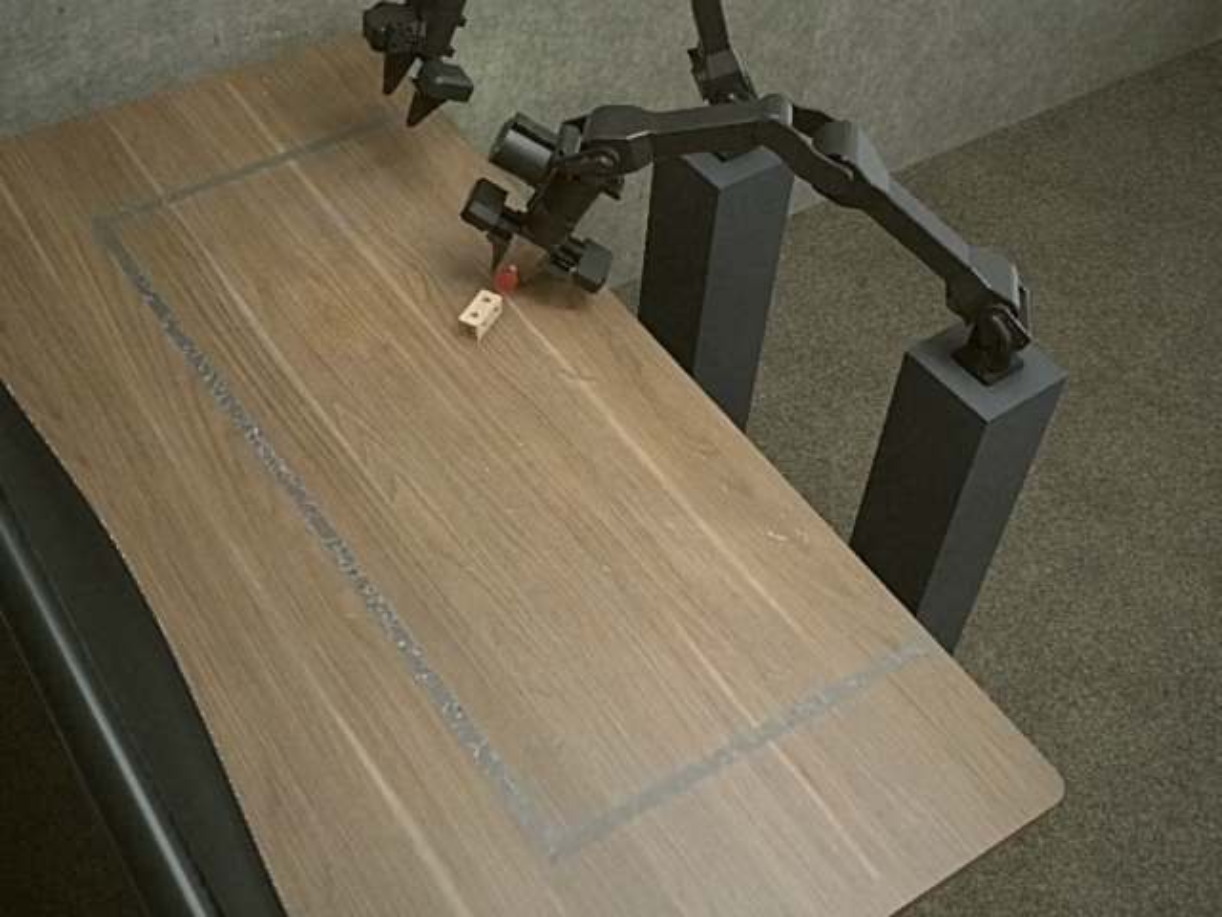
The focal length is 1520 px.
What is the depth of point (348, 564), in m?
1.580
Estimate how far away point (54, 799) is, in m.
2.199
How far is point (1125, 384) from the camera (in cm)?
289.5
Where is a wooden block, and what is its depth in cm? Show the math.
Location: (482, 319)
Opposite edges: (463, 336), (496, 294)
Size in pixels = sqrt((496 - 463)^2 + (336 - 294)^2) = 53 px
True size: about 6.6 cm
Distance from the camera = focal length * true size / size in pixels = 1520 * 6.6 / 53 = 189.3 cm
